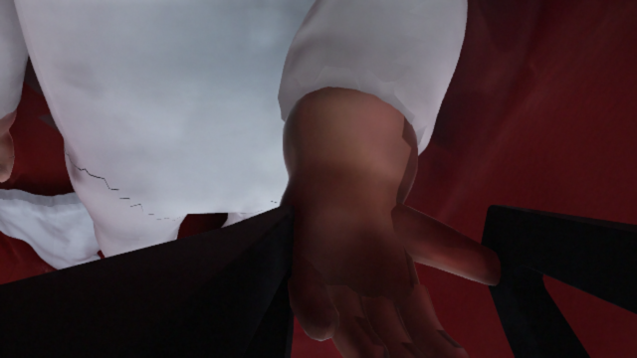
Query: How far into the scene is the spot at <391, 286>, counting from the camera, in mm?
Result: 75 millimetres.
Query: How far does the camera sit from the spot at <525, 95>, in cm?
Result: 21.9 centimetres.
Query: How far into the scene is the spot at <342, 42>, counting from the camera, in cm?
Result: 9.3 centimetres.
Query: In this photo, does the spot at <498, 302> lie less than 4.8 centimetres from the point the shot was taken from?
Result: No.
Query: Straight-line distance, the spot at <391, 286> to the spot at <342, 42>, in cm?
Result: 5.7 centimetres.
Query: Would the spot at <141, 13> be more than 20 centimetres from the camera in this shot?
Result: No.
